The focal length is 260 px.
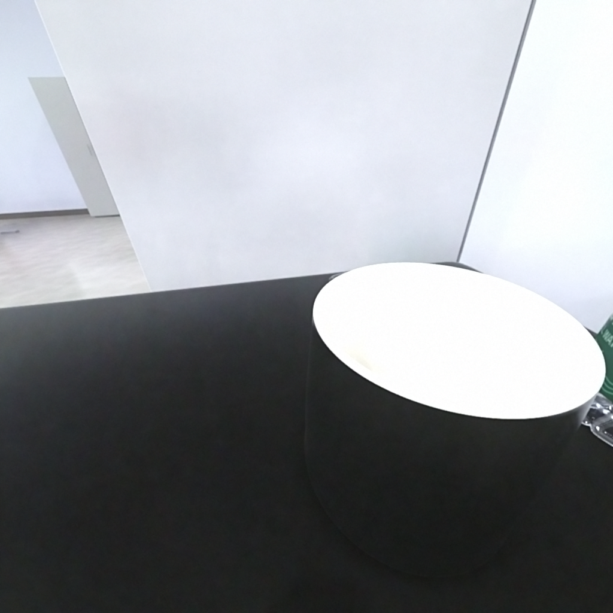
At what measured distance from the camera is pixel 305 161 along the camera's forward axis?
27.1 centimetres

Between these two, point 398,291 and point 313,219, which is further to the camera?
point 313,219

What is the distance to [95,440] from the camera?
0.15 meters

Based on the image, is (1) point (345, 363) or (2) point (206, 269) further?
(2) point (206, 269)

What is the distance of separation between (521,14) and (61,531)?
1.611ft

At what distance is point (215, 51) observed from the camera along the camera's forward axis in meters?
0.22

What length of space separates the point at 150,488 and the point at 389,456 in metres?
0.12

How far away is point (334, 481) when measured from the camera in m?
0.09

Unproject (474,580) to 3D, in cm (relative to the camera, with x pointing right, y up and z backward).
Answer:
(6.2, -10.2, -9.5)

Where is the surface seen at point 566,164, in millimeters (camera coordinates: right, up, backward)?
(223, 122, -221)

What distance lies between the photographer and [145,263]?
30.3 centimetres

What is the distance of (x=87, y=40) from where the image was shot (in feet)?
0.67

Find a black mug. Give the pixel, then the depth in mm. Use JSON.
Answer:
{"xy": [460, 421], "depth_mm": 55}

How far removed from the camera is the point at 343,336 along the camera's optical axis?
0.443ft

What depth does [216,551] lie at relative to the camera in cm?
10.5

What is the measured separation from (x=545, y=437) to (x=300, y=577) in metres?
0.10

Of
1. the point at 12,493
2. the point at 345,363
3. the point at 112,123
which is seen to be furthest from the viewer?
the point at 112,123

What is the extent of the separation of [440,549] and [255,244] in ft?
0.96
